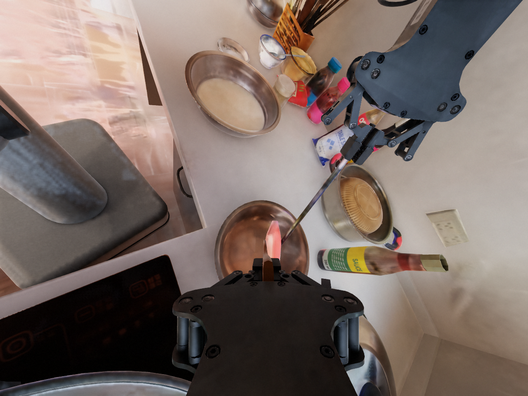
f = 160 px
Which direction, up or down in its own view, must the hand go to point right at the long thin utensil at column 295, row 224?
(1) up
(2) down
(1)
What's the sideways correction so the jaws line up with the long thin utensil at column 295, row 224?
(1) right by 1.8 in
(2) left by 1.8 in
(1)
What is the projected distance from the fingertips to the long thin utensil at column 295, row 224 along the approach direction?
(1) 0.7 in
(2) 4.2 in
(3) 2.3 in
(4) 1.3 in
(2)
